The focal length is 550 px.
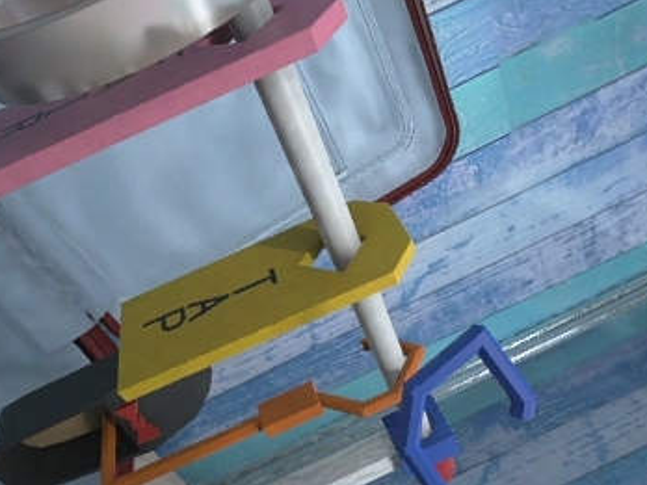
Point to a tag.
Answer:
[194, 307]

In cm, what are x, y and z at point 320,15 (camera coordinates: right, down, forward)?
(-0.1, -6.1, 15.4)

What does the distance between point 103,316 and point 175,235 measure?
4.25 inches

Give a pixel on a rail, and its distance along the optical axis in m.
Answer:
(322, 188), 0.204 m

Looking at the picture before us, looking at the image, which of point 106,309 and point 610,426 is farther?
point 610,426

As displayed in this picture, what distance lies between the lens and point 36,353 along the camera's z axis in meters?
0.508

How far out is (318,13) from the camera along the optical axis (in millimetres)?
155

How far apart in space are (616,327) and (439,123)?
555mm

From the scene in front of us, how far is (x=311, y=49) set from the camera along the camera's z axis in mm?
154

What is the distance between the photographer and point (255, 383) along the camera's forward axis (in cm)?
82.8

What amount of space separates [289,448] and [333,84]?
2.015 ft

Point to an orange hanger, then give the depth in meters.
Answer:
(292, 413), 0.275 meters

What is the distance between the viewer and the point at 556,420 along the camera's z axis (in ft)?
2.656

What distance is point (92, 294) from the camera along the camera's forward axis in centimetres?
51.7

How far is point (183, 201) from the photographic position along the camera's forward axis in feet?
1.776

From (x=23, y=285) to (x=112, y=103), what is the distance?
1.246 ft

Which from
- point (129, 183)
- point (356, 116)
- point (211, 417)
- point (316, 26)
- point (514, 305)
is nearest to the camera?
point (316, 26)

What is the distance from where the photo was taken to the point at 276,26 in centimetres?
15.9

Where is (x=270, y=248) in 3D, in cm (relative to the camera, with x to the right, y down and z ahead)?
(-2.4, 0.3, 24.6)

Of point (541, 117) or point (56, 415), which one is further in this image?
point (541, 117)
